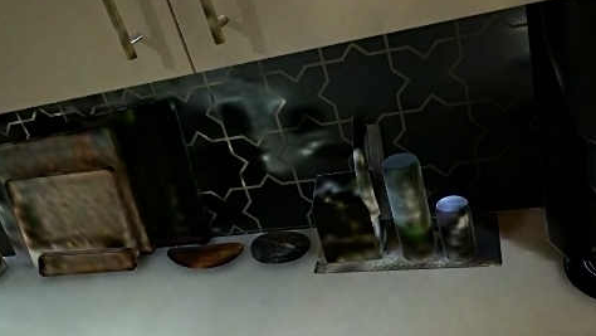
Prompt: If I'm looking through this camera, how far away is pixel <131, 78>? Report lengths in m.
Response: 0.625 m.

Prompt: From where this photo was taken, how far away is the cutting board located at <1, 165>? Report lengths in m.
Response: 1.141 m.

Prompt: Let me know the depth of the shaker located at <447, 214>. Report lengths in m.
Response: 0.844 m.

